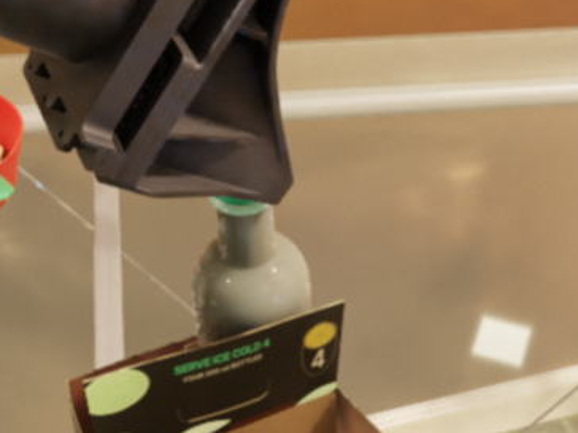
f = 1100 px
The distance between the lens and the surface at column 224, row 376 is 43 cm.
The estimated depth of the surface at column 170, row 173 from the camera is 36 cm.
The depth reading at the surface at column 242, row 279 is 42 cm.
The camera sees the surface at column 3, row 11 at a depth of 30 cm.
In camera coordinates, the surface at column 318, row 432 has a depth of 49 cm.
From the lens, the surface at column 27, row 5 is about 30 cm away.
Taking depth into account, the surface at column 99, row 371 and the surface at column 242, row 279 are 10 cm apart.
